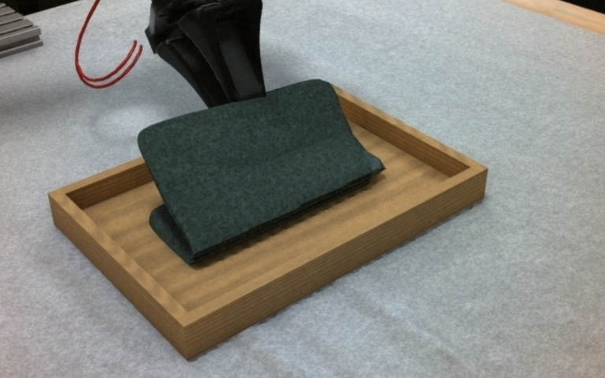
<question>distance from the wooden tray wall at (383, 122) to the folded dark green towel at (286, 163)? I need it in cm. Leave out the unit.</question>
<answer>10.7</answer>
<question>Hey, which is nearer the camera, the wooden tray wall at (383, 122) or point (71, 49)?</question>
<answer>wooden tray wall at (383, 122)</answer>
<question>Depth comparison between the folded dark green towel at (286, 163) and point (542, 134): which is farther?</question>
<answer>point (542, 134)</answer>
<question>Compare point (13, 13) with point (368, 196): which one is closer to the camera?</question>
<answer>point (368, 196)</answer>
